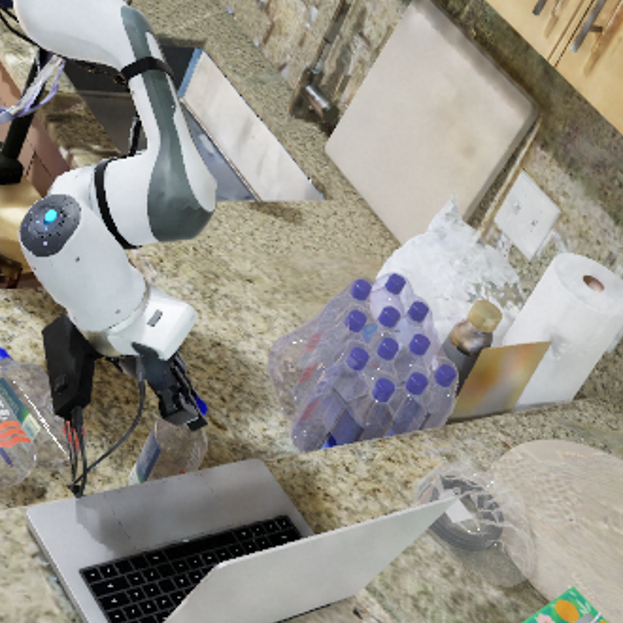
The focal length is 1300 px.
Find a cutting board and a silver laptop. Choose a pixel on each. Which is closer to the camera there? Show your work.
Cutting board: at (429, 91), depth: about 239.6 cm
Silver laptop: at (146, 584), depth: about 137.8 cm
Depths: 137.8 < 239.6
Closer to the camera: silver laptop
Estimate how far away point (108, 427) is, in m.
1.72
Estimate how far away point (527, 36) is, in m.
1.87
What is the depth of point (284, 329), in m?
2.06
